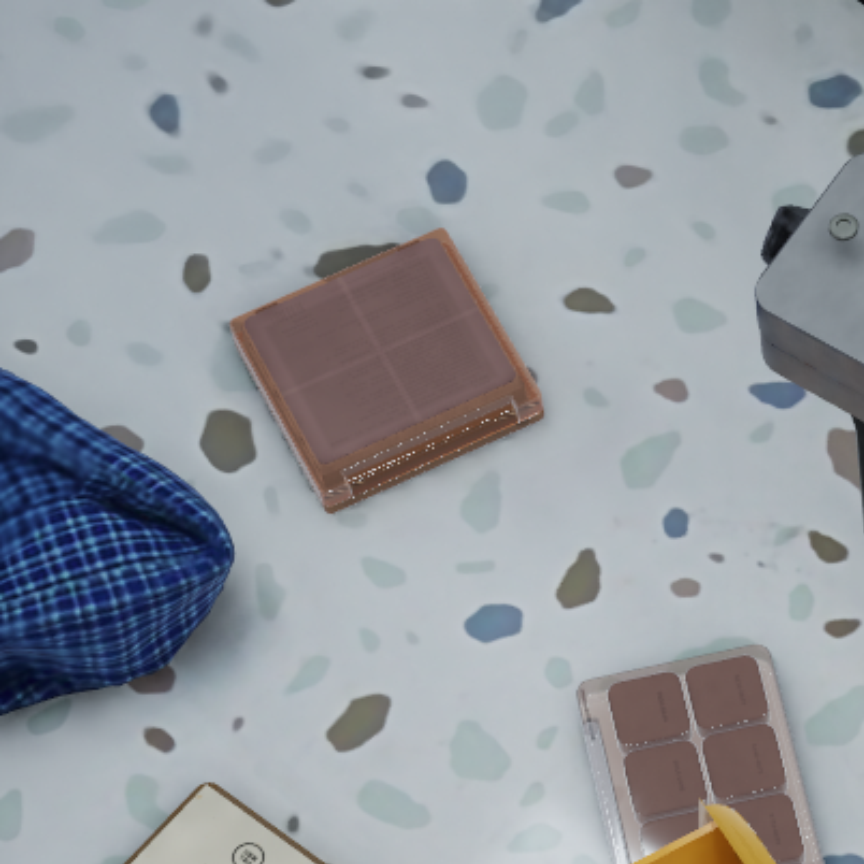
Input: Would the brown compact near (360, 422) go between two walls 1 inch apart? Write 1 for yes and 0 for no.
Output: 0
